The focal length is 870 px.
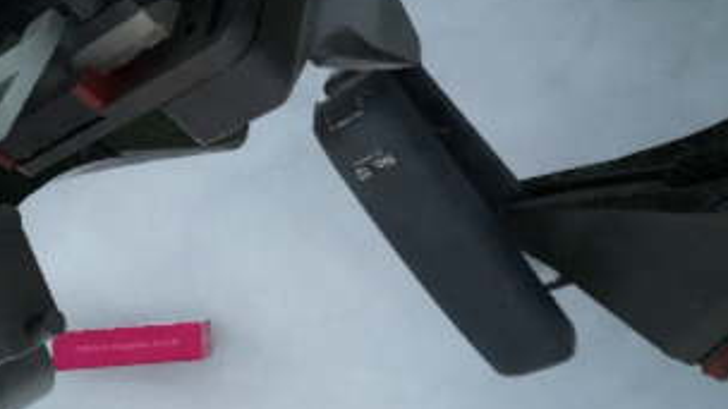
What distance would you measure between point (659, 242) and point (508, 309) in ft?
0.176

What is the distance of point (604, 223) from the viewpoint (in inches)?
11.97

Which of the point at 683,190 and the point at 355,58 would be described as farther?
the point at 683,190

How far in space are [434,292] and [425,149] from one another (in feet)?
0.177

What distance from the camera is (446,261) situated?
29.4cm

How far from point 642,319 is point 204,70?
0.220 m

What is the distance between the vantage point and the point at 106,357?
0.375 metres

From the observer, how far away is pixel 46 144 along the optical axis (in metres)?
0.160

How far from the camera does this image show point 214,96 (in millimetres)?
145

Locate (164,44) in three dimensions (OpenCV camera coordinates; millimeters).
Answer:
(-36, -29, 155)

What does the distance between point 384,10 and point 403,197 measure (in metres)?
0.073

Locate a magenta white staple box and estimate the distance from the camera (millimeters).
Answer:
[154, 350], 377 millimeters

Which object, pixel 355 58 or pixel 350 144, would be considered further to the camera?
pixel 350 144

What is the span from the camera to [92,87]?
14.9 centimetres

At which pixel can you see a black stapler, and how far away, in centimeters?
(410, 120), 28.0 centimeters

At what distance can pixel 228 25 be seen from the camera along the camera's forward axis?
13.7 centimetres

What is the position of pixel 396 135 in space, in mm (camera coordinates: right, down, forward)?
(10, -22, 276)

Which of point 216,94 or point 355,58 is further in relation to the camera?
point 355,58

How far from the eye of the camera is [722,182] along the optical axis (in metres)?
0.287
